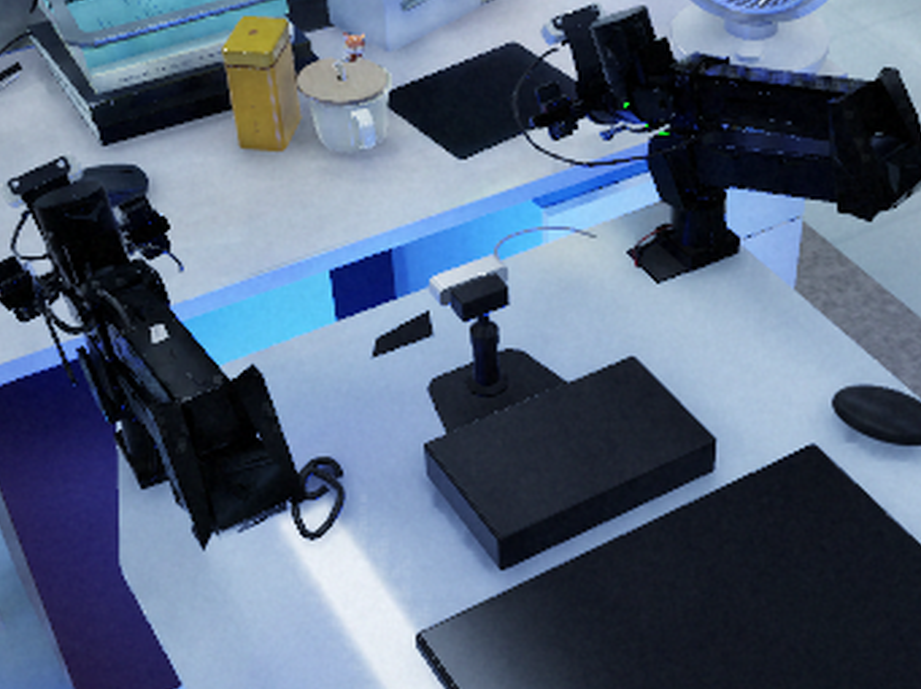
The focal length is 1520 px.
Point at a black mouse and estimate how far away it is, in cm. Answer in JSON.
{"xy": [900, 414], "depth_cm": 142.1}
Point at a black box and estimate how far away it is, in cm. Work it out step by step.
Position in the image: (555, 479)
Edges: (454, 511), (685, 408)
Apparent span = sqrt((685 - 454)**2 + (511 - 408)**2) = 253 px
Real span ~ 23.4 cm
Distance from the camera = focal length * real span / apparent span = 1520 * 23.4 / 253 = 140.6 cm
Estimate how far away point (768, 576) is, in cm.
129.4
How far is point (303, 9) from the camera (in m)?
2.020
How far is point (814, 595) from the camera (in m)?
1.280
